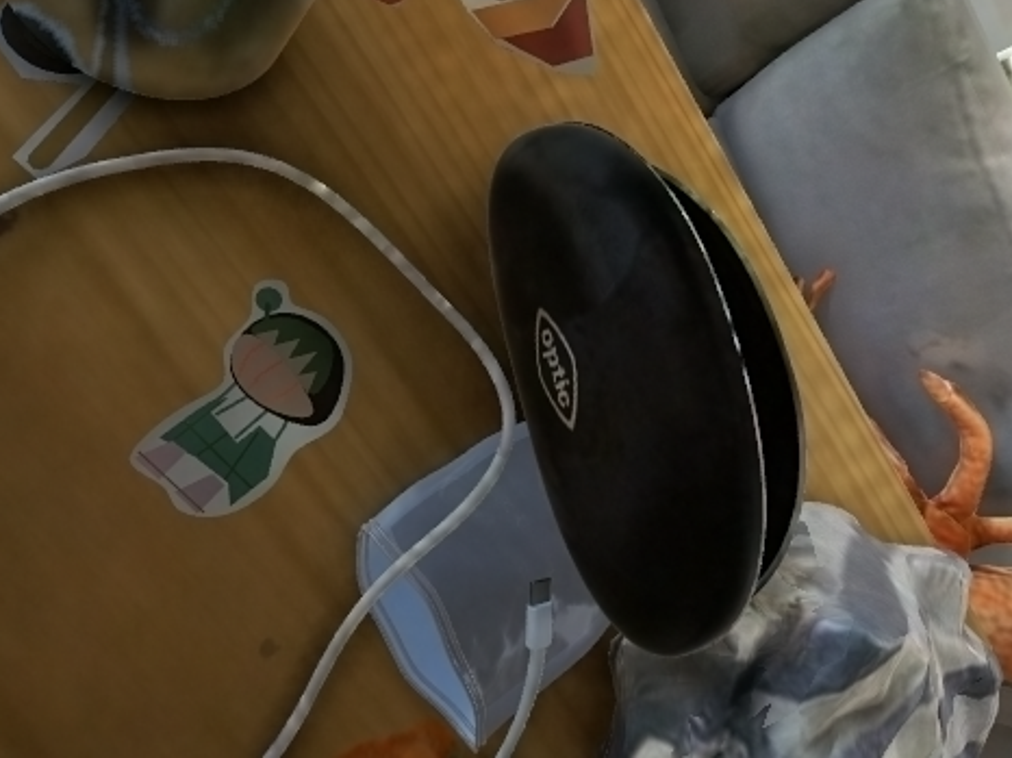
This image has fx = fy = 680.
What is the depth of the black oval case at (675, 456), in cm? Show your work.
Physical size ≈ 14.2 cm
Edges: (587, 124), (723, 636)
Apparent size = √((723 − 587)² + (636 − 124)²) = 530 px
Distance from the camera = focal length × physical size ÷ apparent size = 680 × 14.2 ÷ 530 = 18.2 cm
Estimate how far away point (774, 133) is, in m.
1.080
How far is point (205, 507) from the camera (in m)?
0.179
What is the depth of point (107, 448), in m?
0.169
